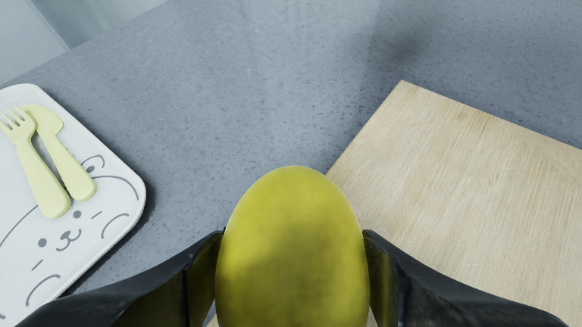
Question: Please estimate how far the light yellow knife at [67, 163] lies from the light yellow fork at [38, 171].
Answer: Straight-line distance, the light yellow knife at [67, 163] to the light yellow fork at [38, 171]: 21 millimeters.

Question: Please estimate how far the point at [223, 17] lies from the point at [3, 258].
Answer: Straight-line distance, the point at [223, 17] to the point at [3, 258]: 349 millimeters.

Question: Please estimate how far the point at [70, 152] lies from the point at [491, 27].
Answer: Straight-line distance, the point at [70, 152] to the point at [491, 27]: 494 millimeters.

Question: Please estimate how far the point at [427, 170] lies from the point at [339, 291].
Answer: Straight-line distance, the point at [427, 170] to the point at [339, 291]: 146 millimeters.

Question: How far does the point at [281, 21] lie from the point of view of this shot?
Answer: The point at [281, 21] sits 338 millimeters from the camera.

Question: what depth is the light yellow fork at [38, 171] at
Answer: Seen from the camera, the light yellow fork at [38, 171] lies at a depth of 211 millimeters.

